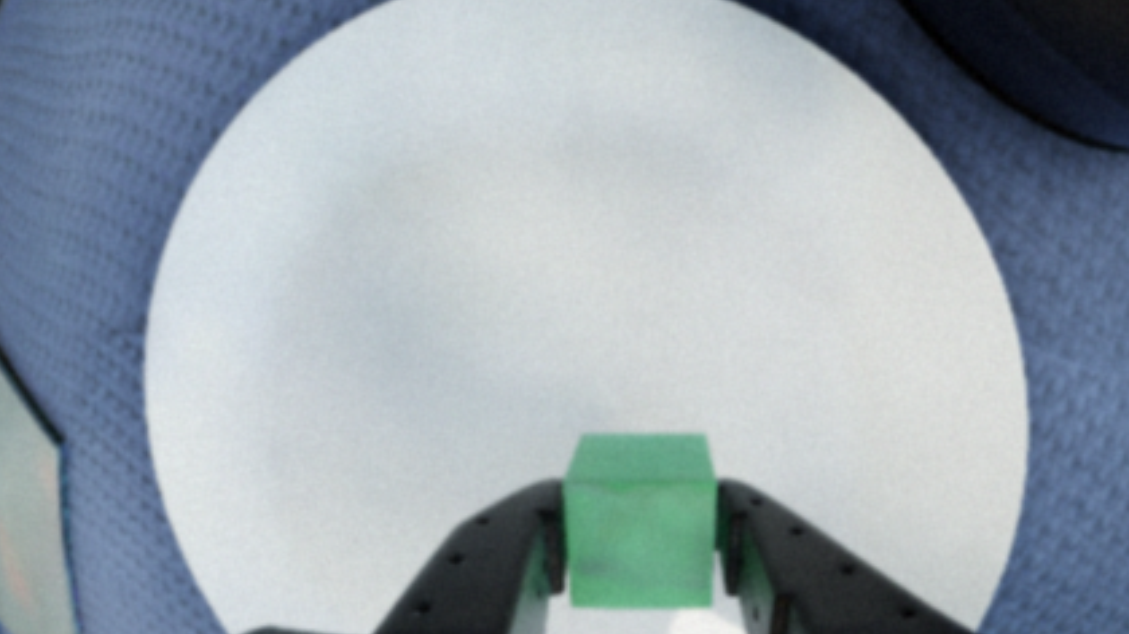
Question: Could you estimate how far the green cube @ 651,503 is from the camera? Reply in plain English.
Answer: That's 0.077 metres.

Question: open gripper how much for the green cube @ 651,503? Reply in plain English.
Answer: I'd estimate 0.020 metres.

